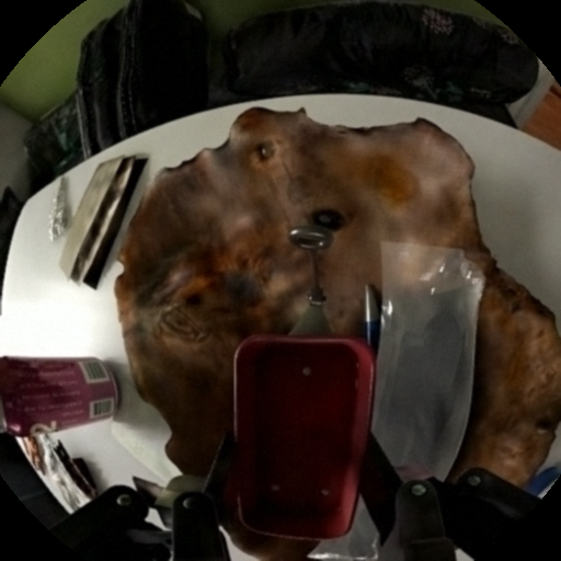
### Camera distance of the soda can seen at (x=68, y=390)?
11.6 cm

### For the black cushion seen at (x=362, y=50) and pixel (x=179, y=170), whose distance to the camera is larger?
the black cushion seen at (x=362, y=50)

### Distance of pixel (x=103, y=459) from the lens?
16.4 cm

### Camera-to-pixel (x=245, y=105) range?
19.4 cm

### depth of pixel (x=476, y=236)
8.2 cm

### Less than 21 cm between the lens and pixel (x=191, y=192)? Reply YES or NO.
YES

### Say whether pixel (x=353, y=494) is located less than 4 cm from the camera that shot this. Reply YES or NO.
NO

